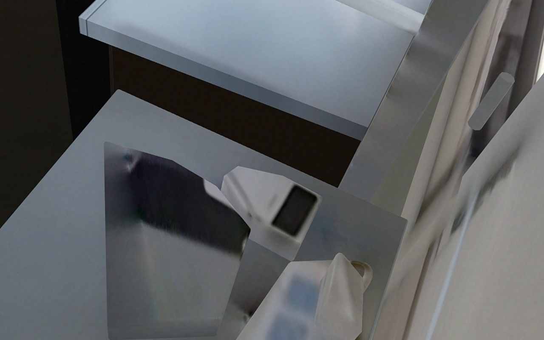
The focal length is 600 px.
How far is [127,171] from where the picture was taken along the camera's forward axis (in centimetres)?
62.2

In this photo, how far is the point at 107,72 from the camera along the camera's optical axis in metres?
1.100

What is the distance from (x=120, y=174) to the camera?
2.029 ft

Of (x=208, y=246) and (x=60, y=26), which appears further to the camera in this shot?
(x=60, y=26)

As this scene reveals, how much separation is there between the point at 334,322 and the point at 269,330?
6.4 cm

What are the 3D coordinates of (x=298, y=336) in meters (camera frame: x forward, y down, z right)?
(0.558, 0.155, 0.024)

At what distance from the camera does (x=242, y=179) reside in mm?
641

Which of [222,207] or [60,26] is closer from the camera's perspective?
[222,207]

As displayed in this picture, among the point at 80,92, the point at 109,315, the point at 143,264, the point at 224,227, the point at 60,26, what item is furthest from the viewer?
the point at 80,92

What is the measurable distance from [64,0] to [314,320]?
65.7cm

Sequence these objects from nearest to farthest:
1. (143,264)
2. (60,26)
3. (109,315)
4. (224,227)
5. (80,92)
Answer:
(109,315) < (143,264) < (224,227) < (60,26) < (80,92)

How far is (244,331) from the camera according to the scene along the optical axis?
0.552 meters

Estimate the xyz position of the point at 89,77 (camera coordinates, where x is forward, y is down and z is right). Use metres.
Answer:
(1.051, -0.161, -0.321)

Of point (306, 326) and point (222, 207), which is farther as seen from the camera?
point (222, 207)

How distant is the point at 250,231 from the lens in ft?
2.074

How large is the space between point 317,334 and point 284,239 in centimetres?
10.2

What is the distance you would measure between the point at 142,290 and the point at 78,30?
571 millimetres

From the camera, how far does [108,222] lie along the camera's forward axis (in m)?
0.585

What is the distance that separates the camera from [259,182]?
643 mm

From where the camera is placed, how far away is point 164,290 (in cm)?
55.5

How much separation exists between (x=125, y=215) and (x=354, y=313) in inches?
9.53

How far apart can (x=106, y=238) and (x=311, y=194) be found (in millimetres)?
218

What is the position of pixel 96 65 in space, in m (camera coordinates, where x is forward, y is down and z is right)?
(1.047, -0.182, -0.307)
